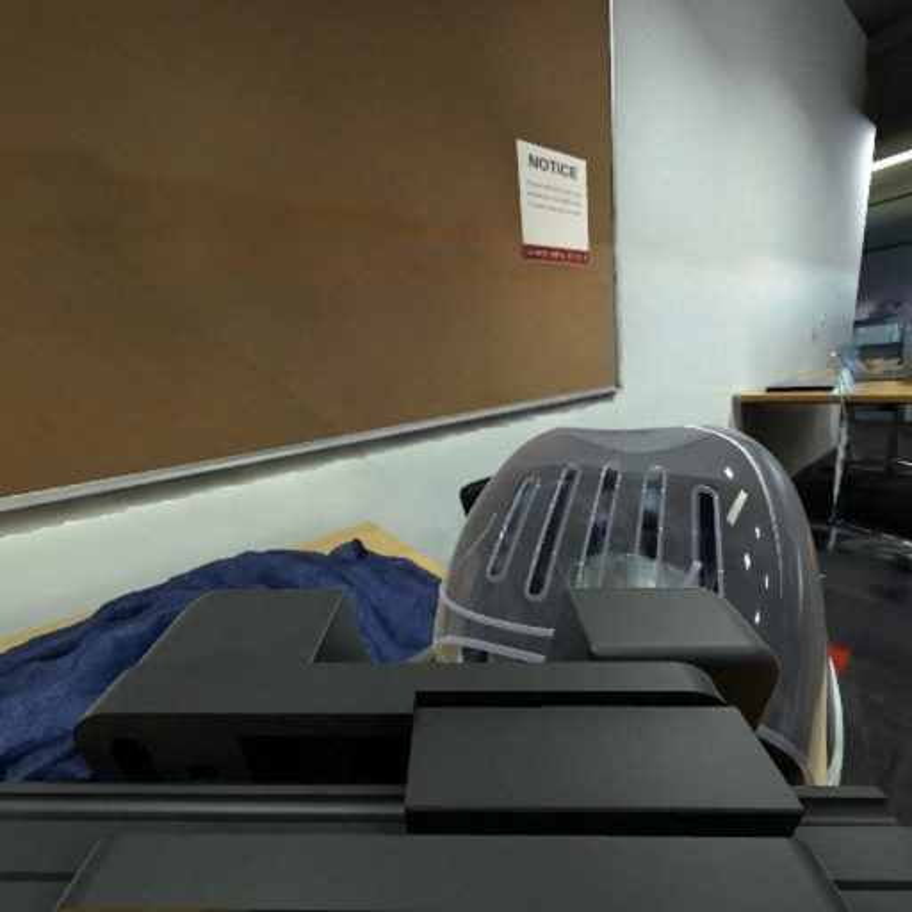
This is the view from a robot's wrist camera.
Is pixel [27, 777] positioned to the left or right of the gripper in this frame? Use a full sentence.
In the photo, pixel [27, 777] is found to the left of the gripper.
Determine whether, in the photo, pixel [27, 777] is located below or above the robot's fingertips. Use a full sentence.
Pixel [27, 777] appears below the robot's fingertips in the photo.
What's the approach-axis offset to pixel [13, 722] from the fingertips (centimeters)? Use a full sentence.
To be level with pixel [13, 722], the gripper must still advance 7.8 centimetres.
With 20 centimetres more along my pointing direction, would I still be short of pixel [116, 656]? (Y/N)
N.
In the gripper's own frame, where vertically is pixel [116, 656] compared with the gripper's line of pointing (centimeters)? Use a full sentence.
From the hand camera's perspective, pixel [116, 656] is offset from the gripper centerline by 16.0 centimetres down.
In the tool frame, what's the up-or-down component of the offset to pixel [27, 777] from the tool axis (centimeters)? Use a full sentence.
In the end effector frame, the vertical misalignment between the approach axis and pixel [27, 777] is 18.5 centimetres down.
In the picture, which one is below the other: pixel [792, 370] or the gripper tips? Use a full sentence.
The gripper tips appear below pixel [792, 370] in the picture.
